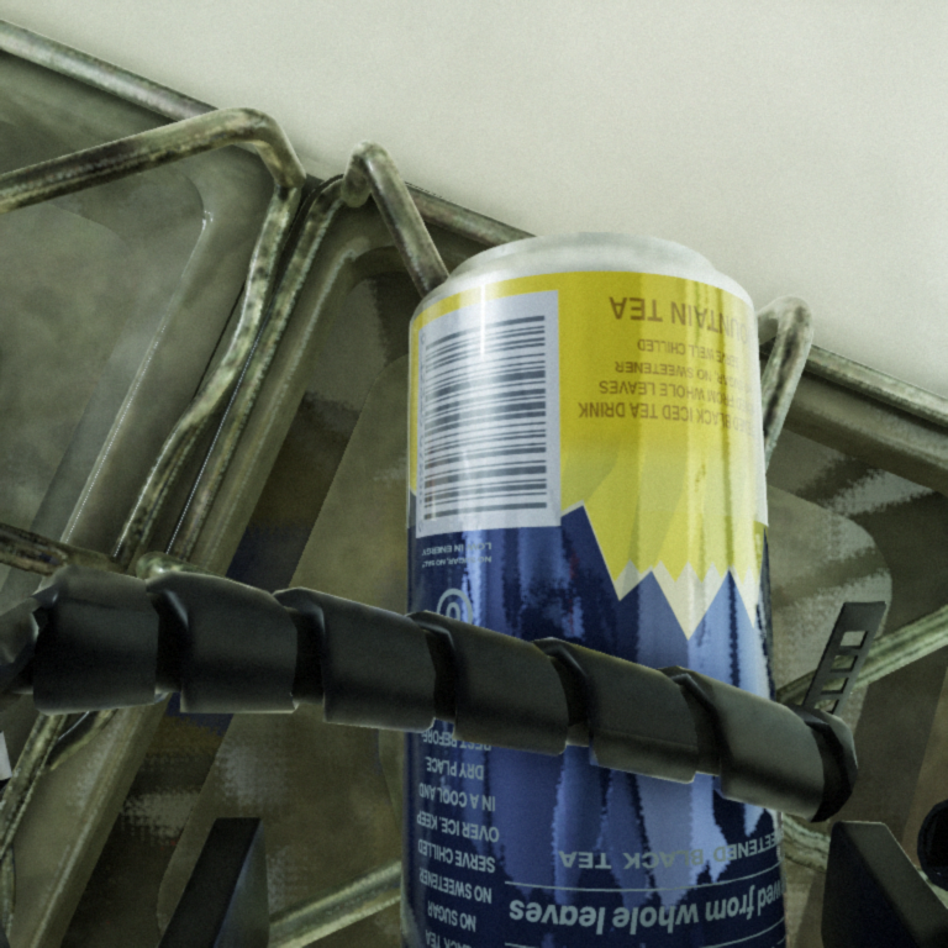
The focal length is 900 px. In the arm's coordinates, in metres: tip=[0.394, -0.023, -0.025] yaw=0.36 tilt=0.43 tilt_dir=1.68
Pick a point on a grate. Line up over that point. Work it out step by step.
Grate: at (377, 169)
Spot straight below the gripper: (521, 798)
Offset right in the image: about -0.029 m
Offset up in the image: about 0.123 m
Image right, in the arm's axes = (cos(yaw), sin(yaw)) = (cos(0.36), sin(0.36)) = (0.936, 0.352)
Image up, in the arm's axes = (-sin(yaw), cos(yaw)) = (-0.352, 0.936)
Move = offset right * image right + offset up * image up = -0.029 * (0.936, 0.352) + 0.123 * (-0.352, 0.936) = (-0.070, 0.105) m
Goal = tip + move = (0.394, -0.023) + (-0.070, 0.105) = (0.324, 0.082) m
Length of the move = sqrt((-0.070)^2 + 0.105^2) = 0.126 m
Lined up already (within 0.02 m)? 0.126 >= 0.02, so no
